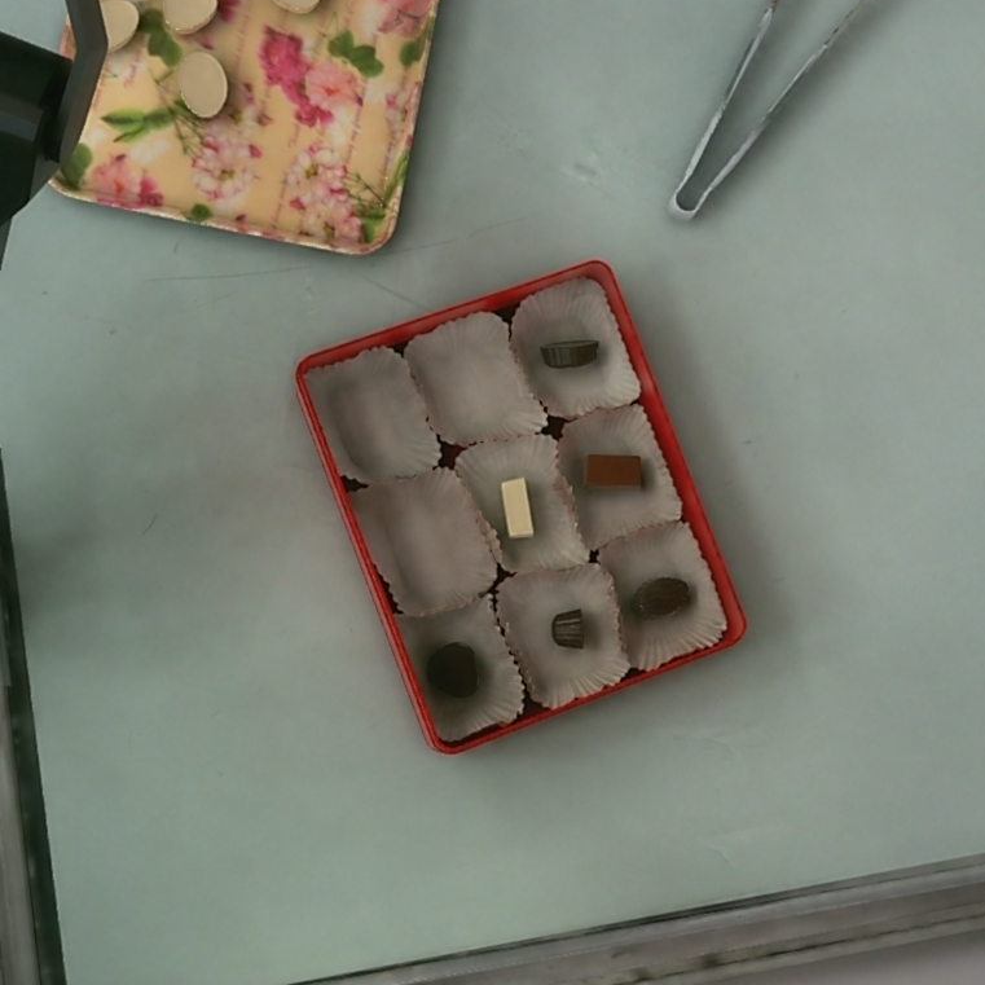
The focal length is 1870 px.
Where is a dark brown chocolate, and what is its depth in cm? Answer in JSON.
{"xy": [651, 596], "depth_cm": 114.8}
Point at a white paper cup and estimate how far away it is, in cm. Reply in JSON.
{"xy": [530, 324], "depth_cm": 117.0}
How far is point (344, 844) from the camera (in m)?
1.117
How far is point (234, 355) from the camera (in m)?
1.140
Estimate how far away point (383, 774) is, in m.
1.126
